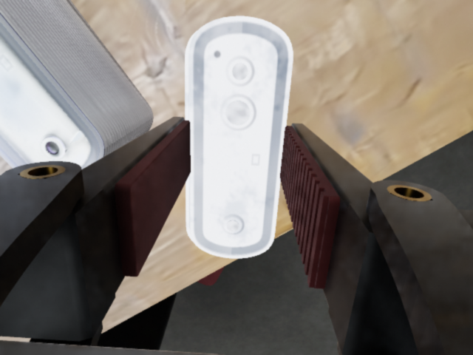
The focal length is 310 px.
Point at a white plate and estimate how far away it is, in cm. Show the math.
Location: (253, 169)
Edge pixels: (240, 16), (240, 258)
Size in pixels = 258 - 16 = 242 px
Real size ≈ 9.9 cm
Distance = focal length × real size / size in pixels = 310 × 9.9 / 242 = 12.7 cm
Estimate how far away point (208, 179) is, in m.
0.131
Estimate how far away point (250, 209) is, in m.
0.135
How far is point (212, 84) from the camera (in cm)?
11.7
